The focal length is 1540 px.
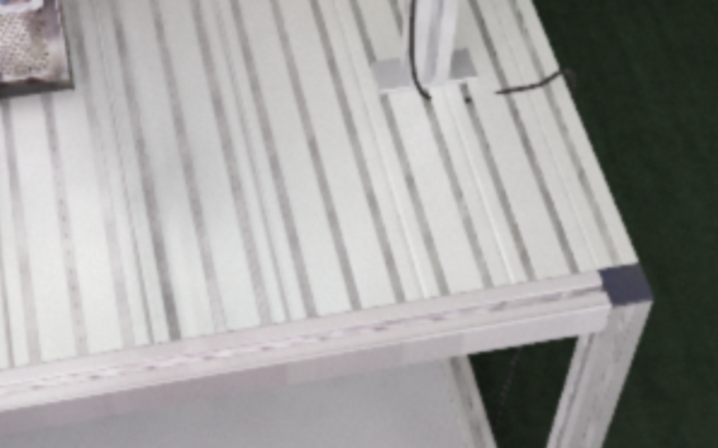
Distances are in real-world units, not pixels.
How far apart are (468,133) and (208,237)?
27.3cm

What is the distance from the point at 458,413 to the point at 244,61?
0.735 meters

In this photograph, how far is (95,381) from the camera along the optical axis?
1292 millimetres

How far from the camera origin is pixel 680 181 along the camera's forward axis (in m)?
2.516

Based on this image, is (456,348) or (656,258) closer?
(456,348)

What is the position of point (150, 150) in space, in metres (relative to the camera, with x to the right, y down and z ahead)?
(-0.196, -0.069, 1.442)

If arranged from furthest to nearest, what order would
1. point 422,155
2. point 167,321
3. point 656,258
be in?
point 656,258 → point 422,155 → point 167,321

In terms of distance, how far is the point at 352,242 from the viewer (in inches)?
54.70

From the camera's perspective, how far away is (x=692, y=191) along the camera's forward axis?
250.5cm

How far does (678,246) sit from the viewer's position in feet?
7.997

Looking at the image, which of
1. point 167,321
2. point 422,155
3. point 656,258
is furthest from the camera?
point 656,258

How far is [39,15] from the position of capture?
1.406m

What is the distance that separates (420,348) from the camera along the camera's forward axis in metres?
1.344

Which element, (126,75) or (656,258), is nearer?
(126,75)

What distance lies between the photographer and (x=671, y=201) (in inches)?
98.08

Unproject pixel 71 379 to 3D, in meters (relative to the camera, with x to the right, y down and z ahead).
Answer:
(-0.245, 0.132, 1.306)

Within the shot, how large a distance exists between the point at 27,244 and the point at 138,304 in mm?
121

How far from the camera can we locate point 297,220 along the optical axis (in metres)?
1.401

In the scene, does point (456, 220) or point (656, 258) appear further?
point (656, 258)

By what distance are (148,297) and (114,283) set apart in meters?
0.041

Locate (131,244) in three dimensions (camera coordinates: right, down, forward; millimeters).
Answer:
(-204, 18, 1377)

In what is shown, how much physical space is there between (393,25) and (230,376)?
43.4cm

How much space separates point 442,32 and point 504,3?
0.522 ft
